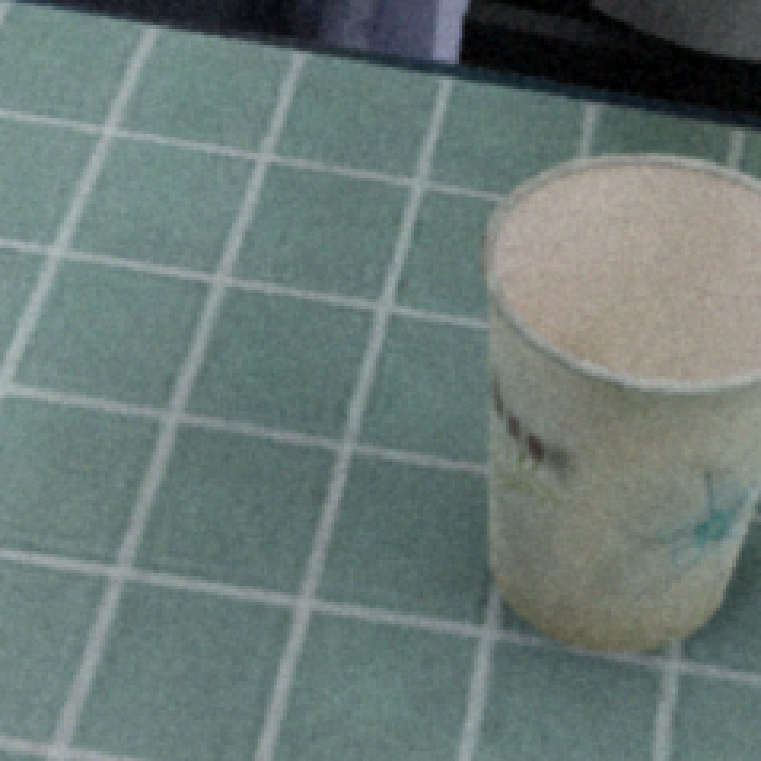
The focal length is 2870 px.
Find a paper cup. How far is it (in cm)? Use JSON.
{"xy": [651, 469], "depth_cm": 55.3}
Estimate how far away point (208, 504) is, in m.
0.608
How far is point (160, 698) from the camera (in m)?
0.565
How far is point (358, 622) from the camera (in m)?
0.588
